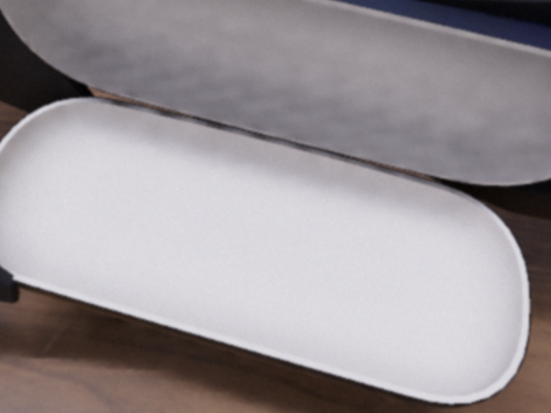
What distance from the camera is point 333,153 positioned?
0.18 m

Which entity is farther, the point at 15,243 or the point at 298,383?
the point at 298,383

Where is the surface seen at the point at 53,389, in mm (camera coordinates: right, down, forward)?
(-81, 67, 208)

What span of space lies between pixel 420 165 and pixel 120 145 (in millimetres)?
99

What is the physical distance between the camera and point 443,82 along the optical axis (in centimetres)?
16.5

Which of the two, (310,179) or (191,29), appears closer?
(191,29)

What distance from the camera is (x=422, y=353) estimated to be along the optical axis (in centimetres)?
17.1

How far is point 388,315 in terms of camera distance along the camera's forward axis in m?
0.18

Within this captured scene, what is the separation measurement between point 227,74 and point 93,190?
0.06 m

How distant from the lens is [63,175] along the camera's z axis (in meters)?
0.19

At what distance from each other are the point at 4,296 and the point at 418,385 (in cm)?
11.7

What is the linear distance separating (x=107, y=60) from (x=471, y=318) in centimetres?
13.9

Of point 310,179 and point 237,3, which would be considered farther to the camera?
point 310,179

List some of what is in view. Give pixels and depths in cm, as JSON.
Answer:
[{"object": "glasses case", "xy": [280, 236], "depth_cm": 18.6}]

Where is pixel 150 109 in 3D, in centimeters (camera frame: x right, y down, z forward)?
(-4.1, -3.2, 18.5)

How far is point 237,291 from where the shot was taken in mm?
175

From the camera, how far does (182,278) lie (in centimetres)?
17.5

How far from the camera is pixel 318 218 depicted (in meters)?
0.19
